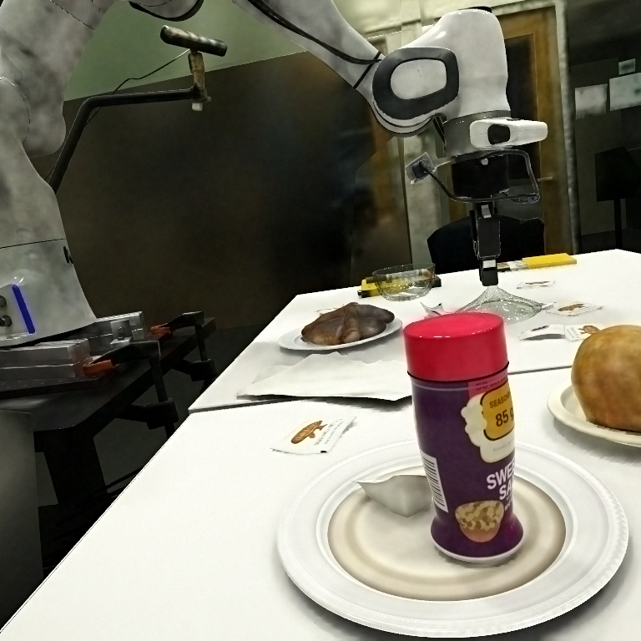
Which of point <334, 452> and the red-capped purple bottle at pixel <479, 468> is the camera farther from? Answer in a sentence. Point <334, 452> is further away.
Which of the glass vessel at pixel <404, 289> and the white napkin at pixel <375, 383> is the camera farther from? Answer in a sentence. The glass vessel is further away.
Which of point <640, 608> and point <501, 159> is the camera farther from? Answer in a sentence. Point <501, 159> is further away.
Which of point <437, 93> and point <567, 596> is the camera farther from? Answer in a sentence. Point <437, 93> is further away.
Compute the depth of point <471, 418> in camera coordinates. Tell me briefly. Depth: 24.8 cm.
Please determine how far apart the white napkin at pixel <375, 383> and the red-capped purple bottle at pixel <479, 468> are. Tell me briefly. approx 30.9 cm
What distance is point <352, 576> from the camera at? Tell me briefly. Roughly 27.4 cm.
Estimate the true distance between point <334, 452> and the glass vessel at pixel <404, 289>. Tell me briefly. Close to 60.6 cm.
